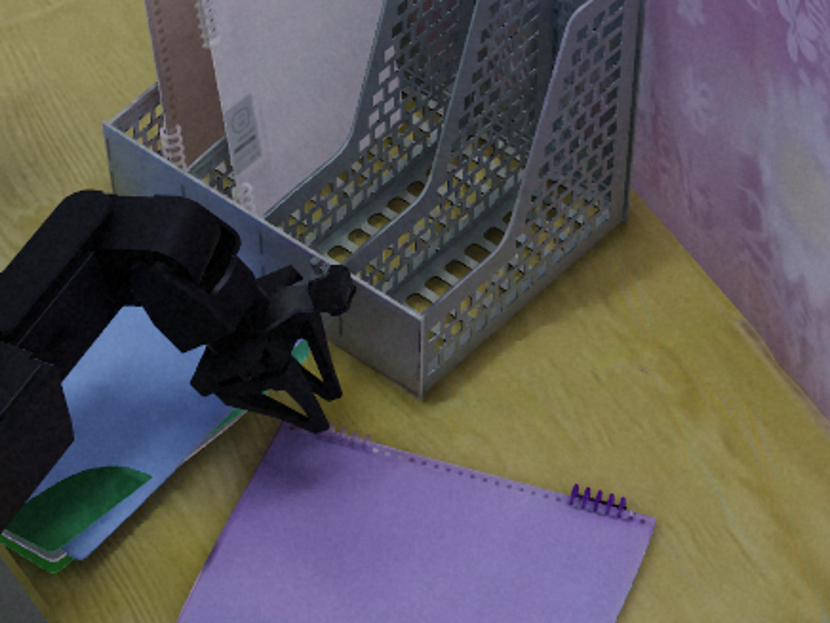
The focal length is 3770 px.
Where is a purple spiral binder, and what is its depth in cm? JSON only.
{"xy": [387, 568], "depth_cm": 272.7}
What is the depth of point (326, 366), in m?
2.771
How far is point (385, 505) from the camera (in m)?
2.769
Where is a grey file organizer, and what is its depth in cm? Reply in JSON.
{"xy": [467, 2], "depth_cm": 295.7}
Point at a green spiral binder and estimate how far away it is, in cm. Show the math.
Position in the image: (35, 532)
Edge pixels: (24, 557), (111, 466)
Span in pixels = √((111 − 24)² + (557 − 466)²) = 126 px
Real span ≈ 9.4 cm
Depth = focal length × real span / span in pixels = 3770 × 9.4 / 126 = 281.3 cm
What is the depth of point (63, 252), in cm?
266.1
